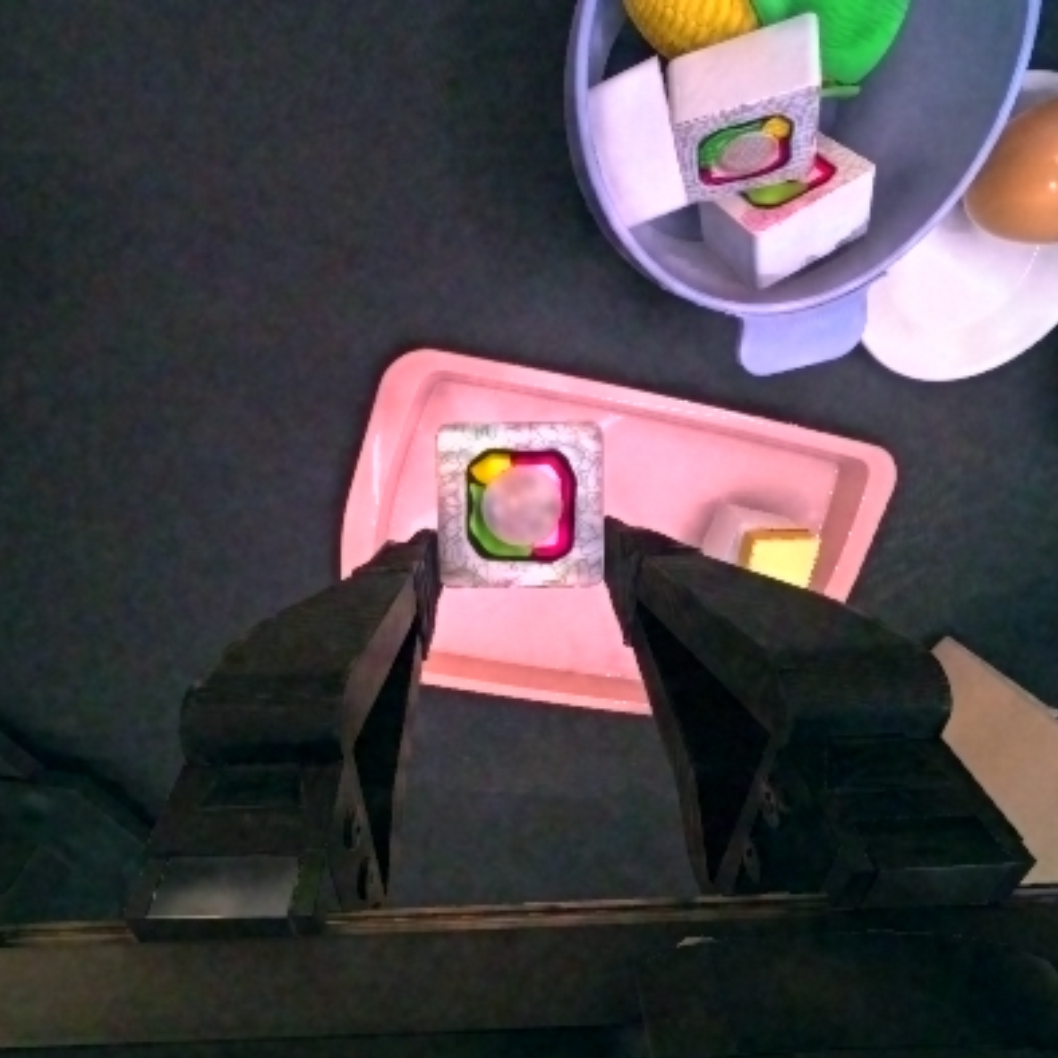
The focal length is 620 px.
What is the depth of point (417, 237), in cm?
21.9
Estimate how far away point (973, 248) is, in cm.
23.1
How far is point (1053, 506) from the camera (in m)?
0.29
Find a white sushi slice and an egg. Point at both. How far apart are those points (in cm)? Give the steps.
White sushi slice: pixel (522, 530), depth ≈ 14.0 cm
Egg: pixel (1029, 181), depth ≈ 19.1 cm
Difference across the image ≈ 19.2 cm
Depth difference = 19.1 − 14.0 = 5.1 cm
Distance = √(difference across the image² + depth difference²) = √(19.2² + 5.1²) = 19.9 cm
